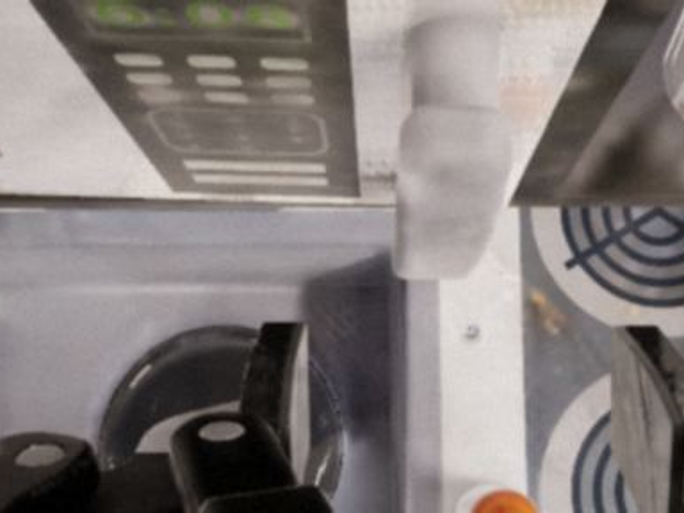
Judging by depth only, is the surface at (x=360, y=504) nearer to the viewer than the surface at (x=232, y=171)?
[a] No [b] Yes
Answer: [a]
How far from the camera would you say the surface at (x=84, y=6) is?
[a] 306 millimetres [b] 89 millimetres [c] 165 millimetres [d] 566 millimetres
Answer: [c]
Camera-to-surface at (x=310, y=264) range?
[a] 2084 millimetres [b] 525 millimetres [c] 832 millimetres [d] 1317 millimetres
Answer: [b]
